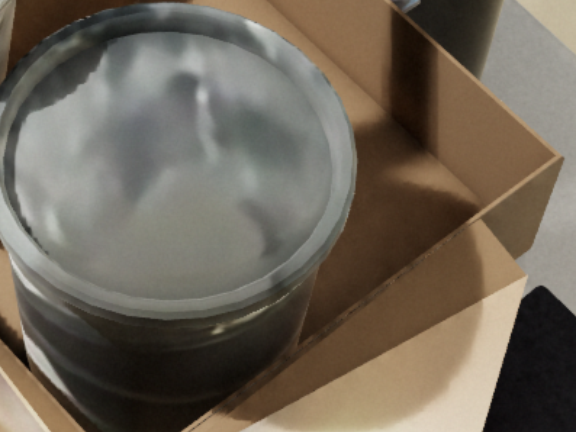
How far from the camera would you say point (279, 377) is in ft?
3.465

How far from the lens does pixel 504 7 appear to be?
2.115 meters

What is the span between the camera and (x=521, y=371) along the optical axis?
119.6cm

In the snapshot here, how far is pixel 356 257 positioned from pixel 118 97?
0.245 m

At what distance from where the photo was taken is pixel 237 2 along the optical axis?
1.315 m

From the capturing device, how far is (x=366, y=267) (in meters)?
1.216

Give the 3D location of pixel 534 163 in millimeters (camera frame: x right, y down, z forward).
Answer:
(149, -32, 1172)

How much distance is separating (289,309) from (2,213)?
0.537 ft

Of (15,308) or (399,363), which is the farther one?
(15,308)

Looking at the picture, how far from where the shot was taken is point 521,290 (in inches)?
43.72

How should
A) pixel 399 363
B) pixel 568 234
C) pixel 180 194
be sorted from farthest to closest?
1. pixel 568 234
2. pixel 399 363
3. pixel 180 194

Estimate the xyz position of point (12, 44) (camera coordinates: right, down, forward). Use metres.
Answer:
(-0.176, -0.110, 1.239)

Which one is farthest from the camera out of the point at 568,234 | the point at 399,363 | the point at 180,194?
the point at 568,234

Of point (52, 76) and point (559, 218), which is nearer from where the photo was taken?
point (52, 76)

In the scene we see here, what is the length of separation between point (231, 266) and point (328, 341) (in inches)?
4.26

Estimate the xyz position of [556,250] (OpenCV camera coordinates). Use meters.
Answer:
(0.271, 0.034, 1.960)

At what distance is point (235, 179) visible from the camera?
39.92 inches

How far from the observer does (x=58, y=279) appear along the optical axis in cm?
95.9

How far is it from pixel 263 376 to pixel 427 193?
0.783ft

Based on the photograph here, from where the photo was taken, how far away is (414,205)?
124.2 cm

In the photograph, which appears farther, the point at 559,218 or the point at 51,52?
the point at 559,218

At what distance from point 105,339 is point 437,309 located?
7.90 inches

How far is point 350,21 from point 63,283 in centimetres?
36.1
